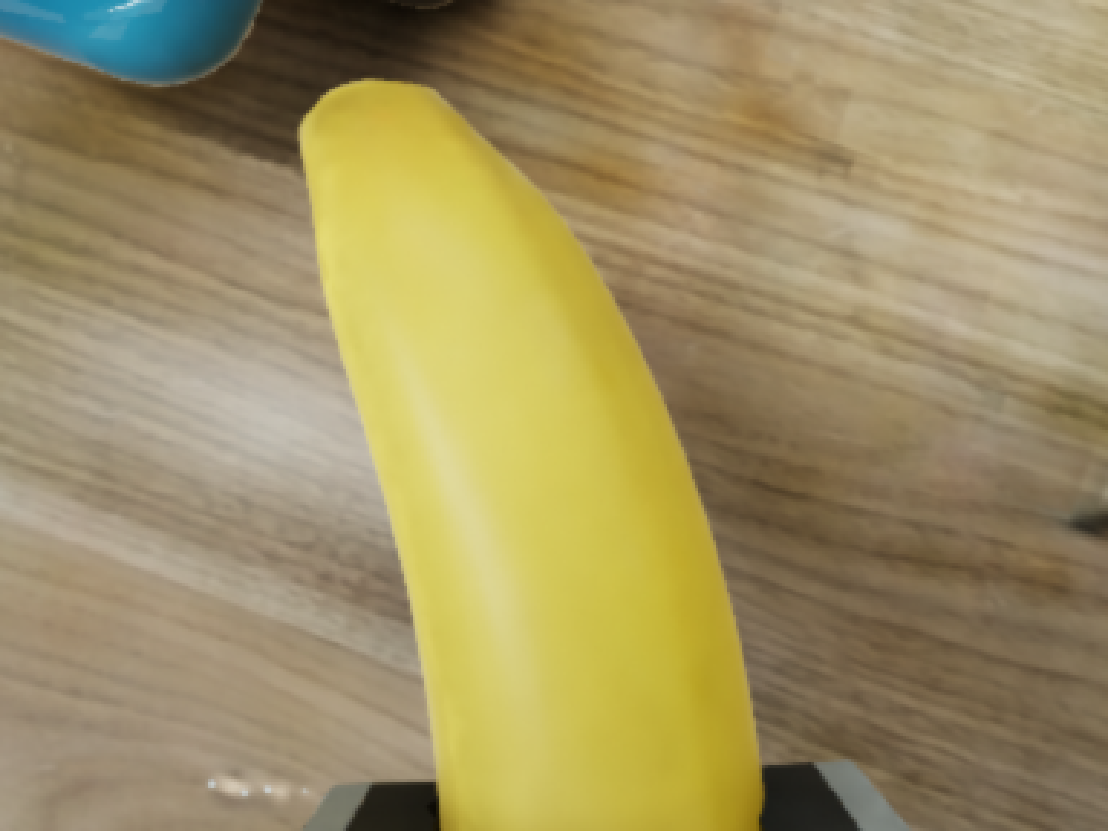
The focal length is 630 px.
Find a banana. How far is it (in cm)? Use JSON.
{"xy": [607, 786], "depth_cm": 5.5}
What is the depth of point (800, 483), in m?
0.165
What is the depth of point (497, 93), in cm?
16.8
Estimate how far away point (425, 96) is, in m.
0.071
